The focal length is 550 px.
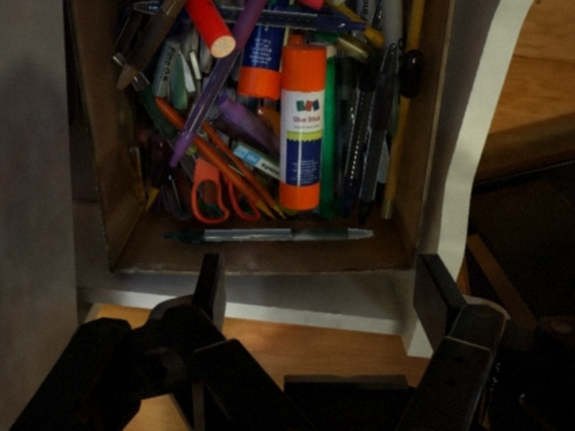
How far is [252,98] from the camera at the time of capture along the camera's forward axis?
0.373 meters

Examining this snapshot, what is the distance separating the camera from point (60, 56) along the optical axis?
0.842 feet

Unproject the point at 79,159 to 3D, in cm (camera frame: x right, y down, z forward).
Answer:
(-16.5, -4.5, 43.3)

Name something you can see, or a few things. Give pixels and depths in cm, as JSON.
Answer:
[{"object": "pencil", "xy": [404, 104], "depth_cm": 34.6}, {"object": "purple pen", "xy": [247, 18], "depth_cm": 31.6}]

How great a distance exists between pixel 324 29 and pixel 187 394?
23.4 cm

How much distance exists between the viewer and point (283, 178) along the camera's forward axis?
0.362m

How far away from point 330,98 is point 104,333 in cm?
25.7

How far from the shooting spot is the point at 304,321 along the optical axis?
363 mm

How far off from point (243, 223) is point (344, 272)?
95 mm

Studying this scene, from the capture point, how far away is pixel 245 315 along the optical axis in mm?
361

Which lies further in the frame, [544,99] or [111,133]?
[544,99]

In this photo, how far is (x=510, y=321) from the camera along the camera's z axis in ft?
0.518

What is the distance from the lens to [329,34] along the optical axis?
1.090ft

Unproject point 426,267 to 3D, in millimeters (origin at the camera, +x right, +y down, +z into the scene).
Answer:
(46, 17, 182)

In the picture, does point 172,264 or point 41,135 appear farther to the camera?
point 172,264

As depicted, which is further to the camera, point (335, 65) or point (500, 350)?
point (335, 65)

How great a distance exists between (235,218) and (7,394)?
0.212 m

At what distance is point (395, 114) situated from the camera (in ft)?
1.143
